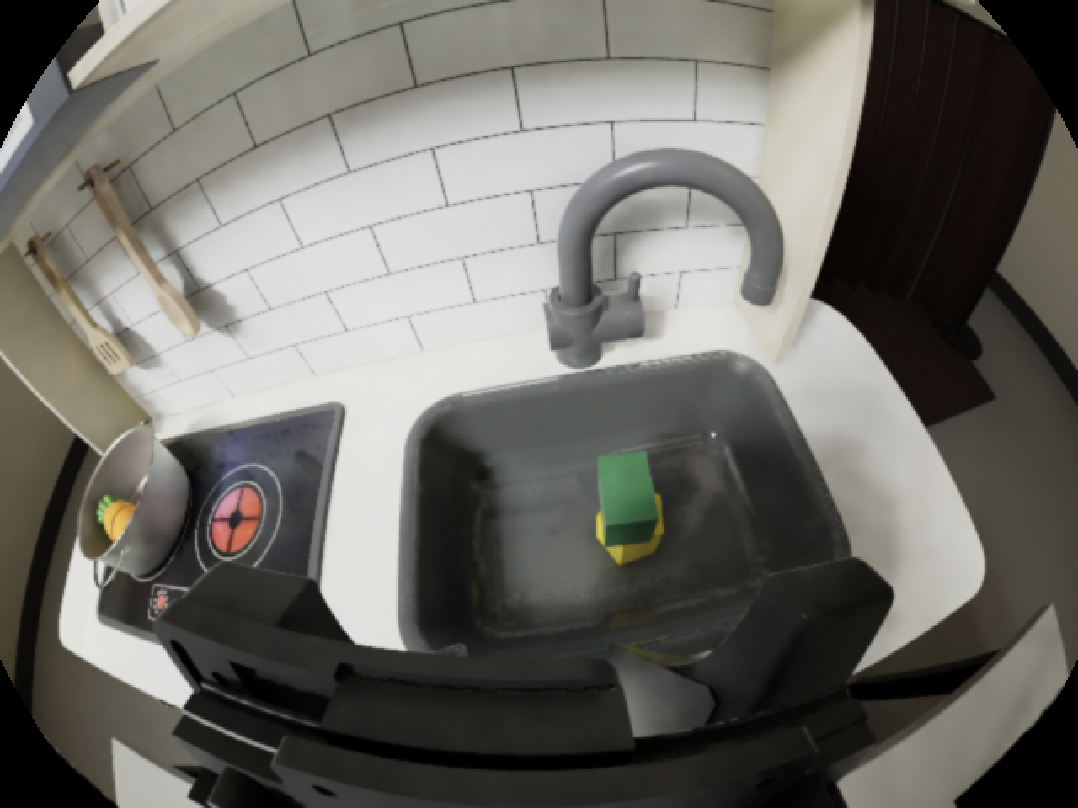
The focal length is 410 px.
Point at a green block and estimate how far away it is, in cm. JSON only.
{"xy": [624, 514], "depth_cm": 19.1}
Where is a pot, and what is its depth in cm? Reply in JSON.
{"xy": [164, 510], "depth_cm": 20.1}
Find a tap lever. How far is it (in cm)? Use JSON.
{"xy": [634, 325], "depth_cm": 24.7}
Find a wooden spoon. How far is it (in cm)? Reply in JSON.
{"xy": [170, 305], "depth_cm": 20.2}
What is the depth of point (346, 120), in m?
0.16
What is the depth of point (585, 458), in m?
0.30
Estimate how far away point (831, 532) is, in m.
0.18
